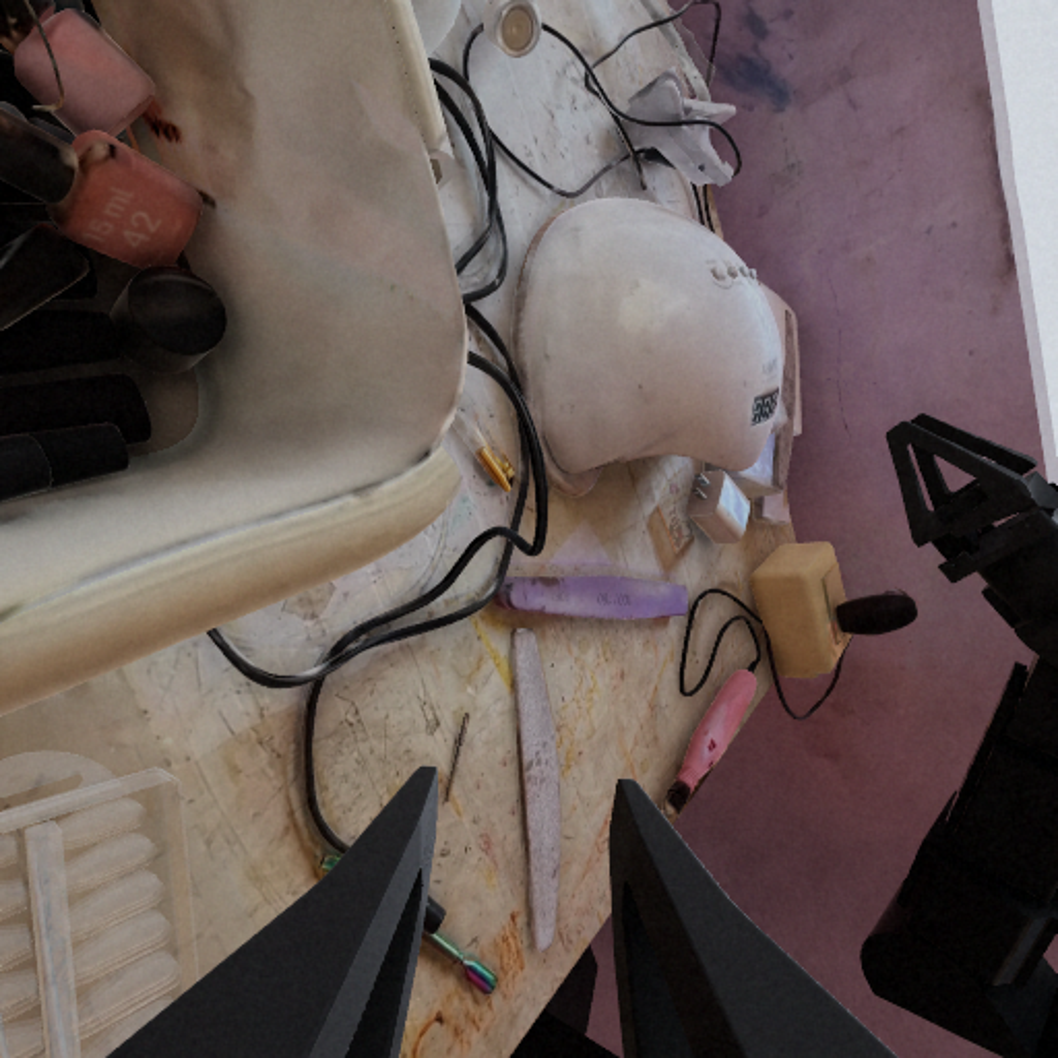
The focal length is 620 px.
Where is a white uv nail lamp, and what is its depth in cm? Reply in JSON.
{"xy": [614, 350], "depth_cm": 32.8}
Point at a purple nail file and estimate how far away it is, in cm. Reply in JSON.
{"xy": [629, 602], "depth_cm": 38.7}
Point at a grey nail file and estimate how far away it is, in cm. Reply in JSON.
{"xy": [544, 899], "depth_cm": 32.7}
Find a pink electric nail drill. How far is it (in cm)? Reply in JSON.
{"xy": [709, 736], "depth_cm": 43.5}
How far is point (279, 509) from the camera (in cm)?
11.8
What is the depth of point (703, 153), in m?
0.422
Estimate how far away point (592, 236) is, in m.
0.343
